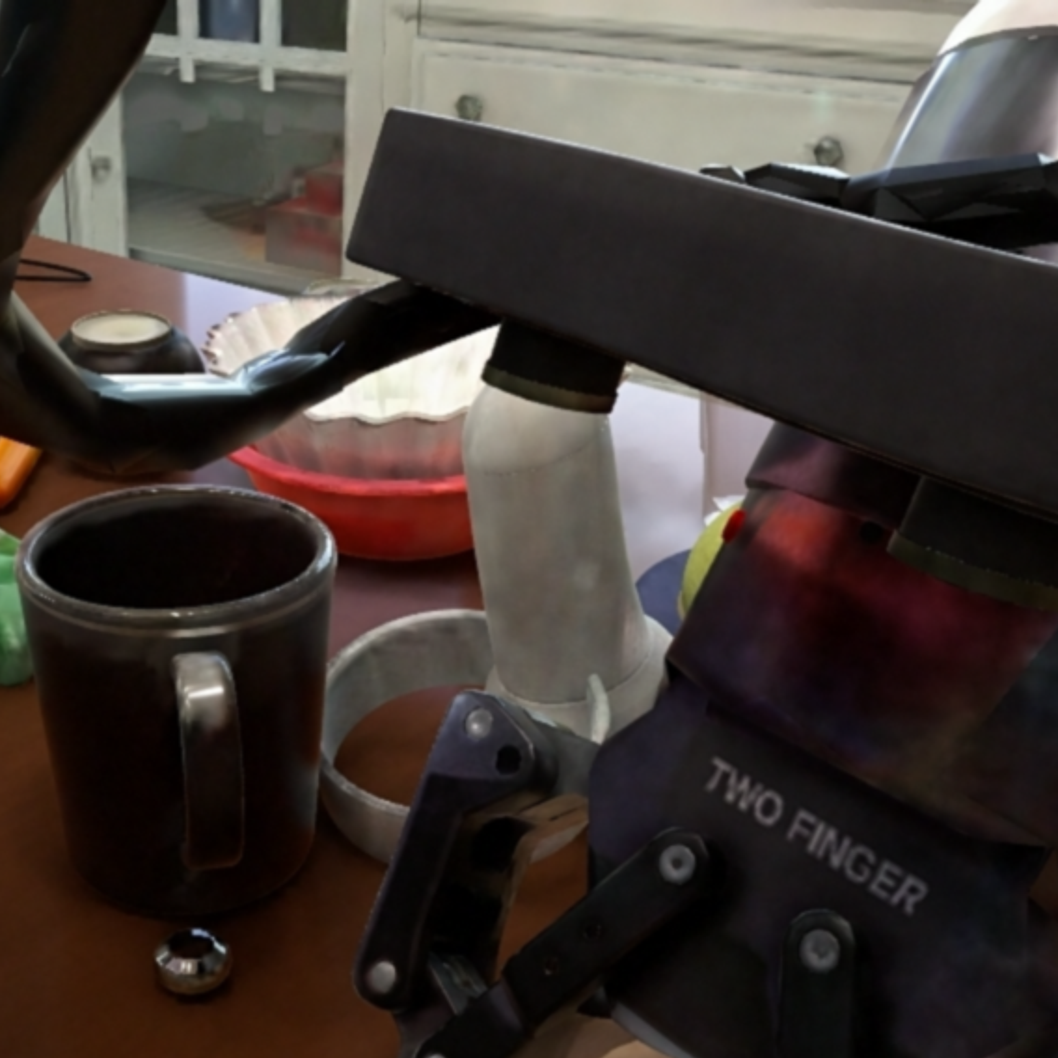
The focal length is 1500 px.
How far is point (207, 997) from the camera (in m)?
0.344
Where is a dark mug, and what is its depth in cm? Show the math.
Pixel: (116, 589)
Edge pixels: (175, 484), (175, 914)
Span in pixels = 914 - 484 = 430 px
Actual span ≈ 10.8 cm
Depth = focal length × actual span / span in pixels = 1500 × 10.8 / 430 = 37.7 cm
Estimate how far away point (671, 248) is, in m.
0.167
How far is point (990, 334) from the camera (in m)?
0.141
